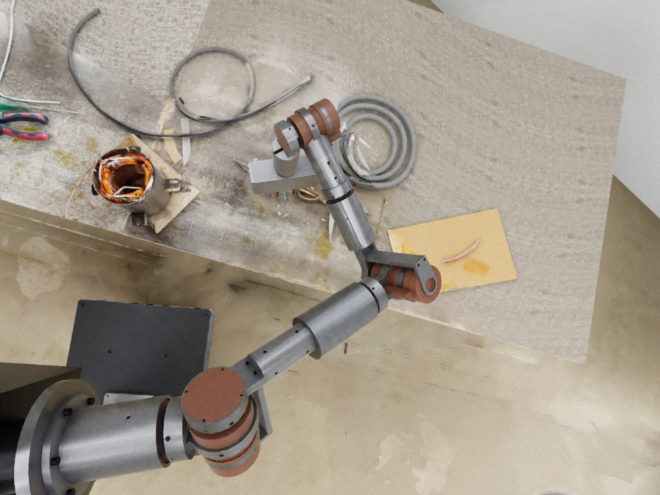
Operator: What is the depth separation between the motor stator located at (122,169) and pixel (548,397), the farther of the two? Tell me briefly.
Robot: Pixel (548,397) is 1.112 m farther back.
Operator: Please identify which of the cardboard sheet located at (437,249) and pixel (195,353) is nearest the camera. Tell me briefly.
Robot: The cardboard sheet located at (437,249) is nearer the lens.
Operator: Tell me the distance from the camera to the black thick cable located at (84,20). Tell me briefly.
Robot: Somewhere near 0.932 m.
Operator: Of pixel (469,297) and pixel (325,404), is the latter farther from the camera? Answer yes or no.
Robot: Yes
Operator: Is pixel (100,115) less than 2 m from the camera? Answer yes or no.
Robot: Yes
